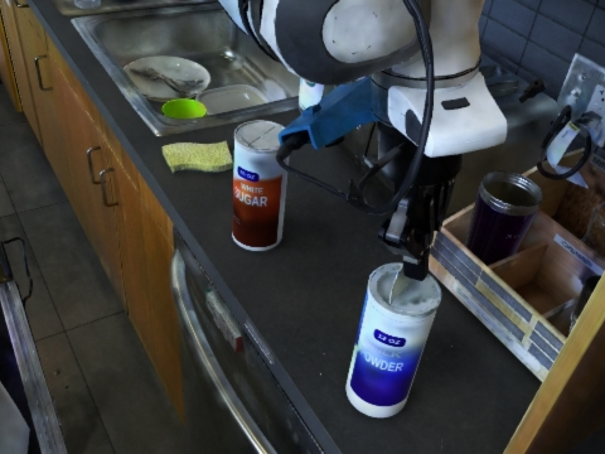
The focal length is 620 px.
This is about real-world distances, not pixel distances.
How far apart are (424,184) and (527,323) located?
34.8 cm

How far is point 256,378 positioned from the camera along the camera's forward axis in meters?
0.867

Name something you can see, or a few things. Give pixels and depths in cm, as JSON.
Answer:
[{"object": "cabinet door", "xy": [83, 153], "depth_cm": 165.6}, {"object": "dishwasher", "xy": [223, 386], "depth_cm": 83.7}, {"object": "yellow sponge", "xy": [216, 155], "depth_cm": 108.5}]

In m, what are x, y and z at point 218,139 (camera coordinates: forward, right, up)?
(1.155, -0.154, 0.162)

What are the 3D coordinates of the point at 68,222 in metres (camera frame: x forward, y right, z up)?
(2.222, -0.819, 0.015)

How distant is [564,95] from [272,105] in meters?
0.557

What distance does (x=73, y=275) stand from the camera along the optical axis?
6.664 feet

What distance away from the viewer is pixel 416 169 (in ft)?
1.237

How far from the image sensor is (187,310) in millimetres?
934

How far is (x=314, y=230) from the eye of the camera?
0.981 meters

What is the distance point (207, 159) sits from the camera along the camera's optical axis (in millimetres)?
1074

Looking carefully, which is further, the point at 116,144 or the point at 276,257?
the point at 116,144

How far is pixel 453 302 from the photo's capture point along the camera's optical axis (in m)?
0.886

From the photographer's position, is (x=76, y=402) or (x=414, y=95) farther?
(x=76, y=402)

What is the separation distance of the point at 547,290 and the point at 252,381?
1.479ft

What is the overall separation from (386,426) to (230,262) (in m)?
0.330

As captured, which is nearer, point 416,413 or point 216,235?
point 416,413

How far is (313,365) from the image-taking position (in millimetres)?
780
